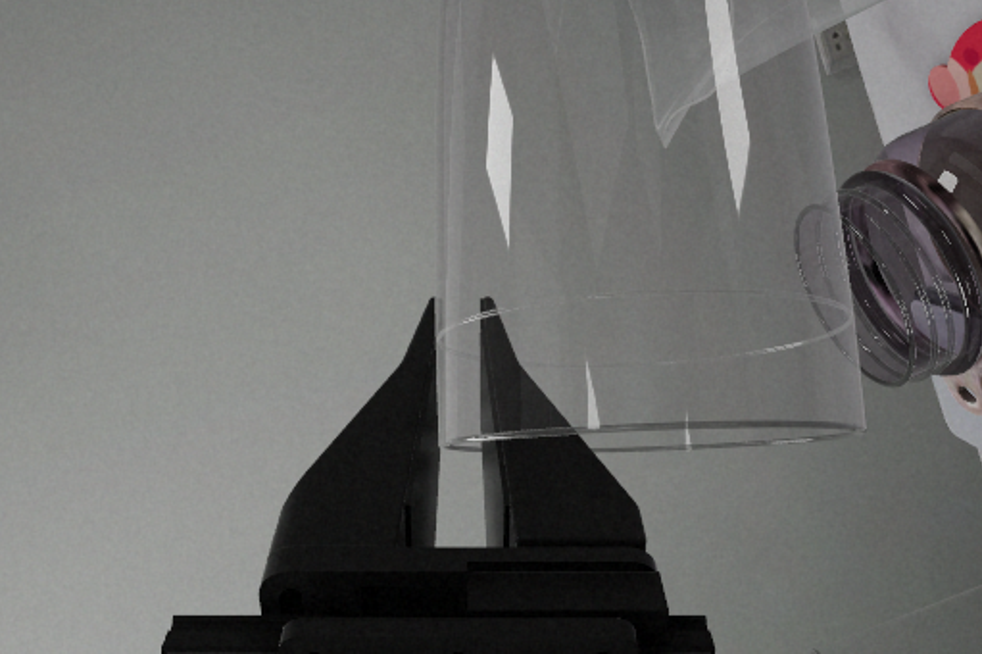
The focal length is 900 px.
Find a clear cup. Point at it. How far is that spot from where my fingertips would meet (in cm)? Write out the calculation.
Where the fingertips would meet: pixel (463, 318), depth: about 21.2 cm
Clear cup: pixel (685, 14), depth: about 16.4 cm
Forward = object depth - fingertip depth = 16.4 - 21.2 = -4.8 cm
Right of the fingertips: about 4.1 cm
Down from the fingertips: about -5.8 cm
Distance = sqrt(forward^2 + right^2 + down^2) = sqrt((-4.8)^2 + 4.1^2 + (-5.8)^2) = 8.6 cm
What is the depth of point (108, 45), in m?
1.200
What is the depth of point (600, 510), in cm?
14.5
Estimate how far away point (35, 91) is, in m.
1.198
